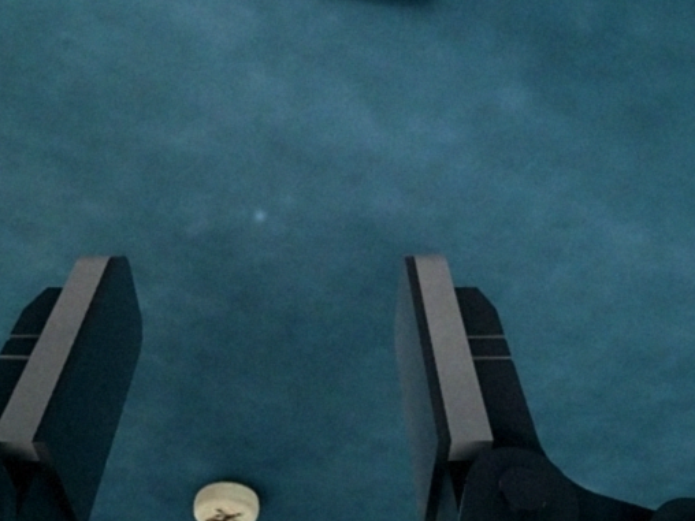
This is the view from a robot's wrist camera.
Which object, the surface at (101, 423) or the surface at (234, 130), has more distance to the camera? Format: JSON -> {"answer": "surface at (234, 130)"}
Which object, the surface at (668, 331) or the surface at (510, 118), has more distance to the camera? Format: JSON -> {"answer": "surface at (668, 331)"}
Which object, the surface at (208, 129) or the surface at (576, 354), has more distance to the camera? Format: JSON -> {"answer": "surface at (576, 354)"}
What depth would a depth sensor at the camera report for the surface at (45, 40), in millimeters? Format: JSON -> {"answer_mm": 150}
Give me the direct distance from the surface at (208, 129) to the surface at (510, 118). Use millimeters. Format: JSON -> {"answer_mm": 78}
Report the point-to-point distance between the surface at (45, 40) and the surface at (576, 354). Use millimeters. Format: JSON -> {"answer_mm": 188}
